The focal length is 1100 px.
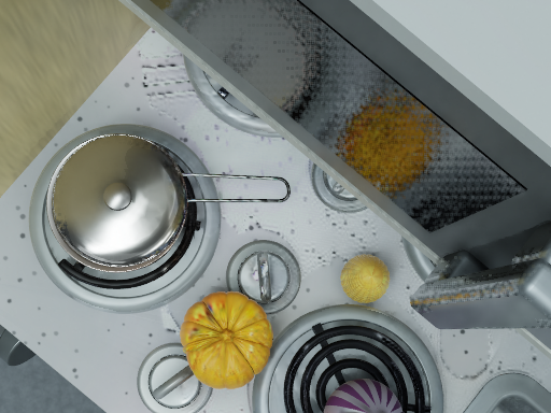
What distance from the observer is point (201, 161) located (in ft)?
2.57

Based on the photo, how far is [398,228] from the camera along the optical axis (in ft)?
1.66

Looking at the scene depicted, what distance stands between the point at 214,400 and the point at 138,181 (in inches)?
6.58

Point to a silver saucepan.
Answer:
(65, 246)

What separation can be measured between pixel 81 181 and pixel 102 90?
0.313 feet

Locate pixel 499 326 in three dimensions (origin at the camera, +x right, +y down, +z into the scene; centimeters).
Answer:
(7.6, 4.1, 37.4)

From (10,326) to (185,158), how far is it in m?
0.17

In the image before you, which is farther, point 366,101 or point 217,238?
point 217,238

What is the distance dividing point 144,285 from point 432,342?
0.21 meters

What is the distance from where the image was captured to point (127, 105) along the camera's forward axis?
79.3cm

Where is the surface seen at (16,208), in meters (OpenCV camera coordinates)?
(-0.183, 0.001, 0.780)

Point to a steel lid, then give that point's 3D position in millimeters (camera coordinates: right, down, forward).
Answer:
[100, 183], at (-115, -15, 724)

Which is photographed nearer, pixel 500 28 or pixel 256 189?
pixel 500 28

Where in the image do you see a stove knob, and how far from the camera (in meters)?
(271, 272), 0.774 meters

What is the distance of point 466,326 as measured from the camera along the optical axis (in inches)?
16.54

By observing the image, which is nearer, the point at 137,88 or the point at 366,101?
the point at 366,101

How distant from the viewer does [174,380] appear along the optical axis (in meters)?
0.75

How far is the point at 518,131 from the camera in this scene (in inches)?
11.43

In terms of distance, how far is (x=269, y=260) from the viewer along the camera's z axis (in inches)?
30.52

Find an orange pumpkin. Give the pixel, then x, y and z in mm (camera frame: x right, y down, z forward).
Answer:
[216, 358], at (-39, 101, 732)

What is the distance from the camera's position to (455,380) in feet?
2.58
